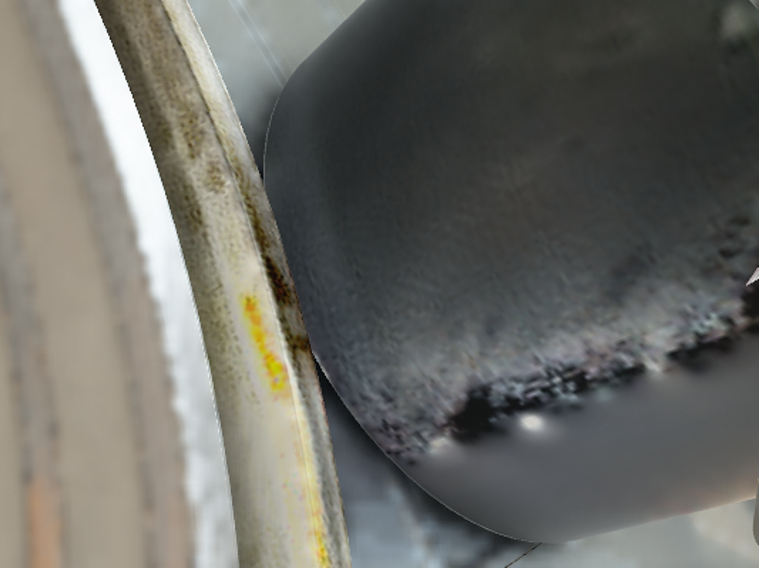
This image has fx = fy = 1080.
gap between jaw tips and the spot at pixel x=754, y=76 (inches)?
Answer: 5.3
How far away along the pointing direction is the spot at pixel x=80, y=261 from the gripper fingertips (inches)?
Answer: 4.7
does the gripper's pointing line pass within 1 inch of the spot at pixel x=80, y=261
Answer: no
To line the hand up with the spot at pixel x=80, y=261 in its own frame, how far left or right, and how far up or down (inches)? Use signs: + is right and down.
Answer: -1.6, 1.1
